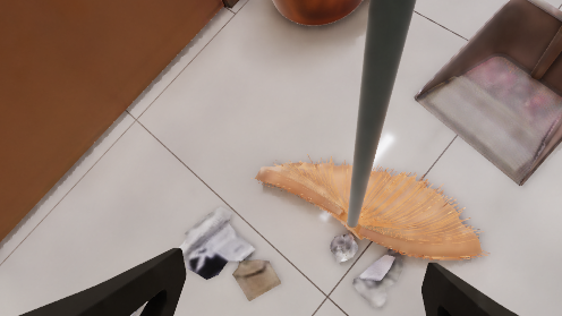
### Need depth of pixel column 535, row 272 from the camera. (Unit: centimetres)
Pixel column 535, row 272 is at a depth of 47.6 cm.

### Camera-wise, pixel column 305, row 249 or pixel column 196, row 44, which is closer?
Depth-wise, of pixel column 305, row 249 and pixel column 196, row 44, the nearer is pixel column 305, row 249.

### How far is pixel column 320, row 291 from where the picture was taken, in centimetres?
The distance between the camera and pixel column 320, row 291 comes out to 55.6 cm.

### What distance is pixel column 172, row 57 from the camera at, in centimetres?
Relative to the camera, pixel column 172, row 57 sits at a depth of 79.6 cm.

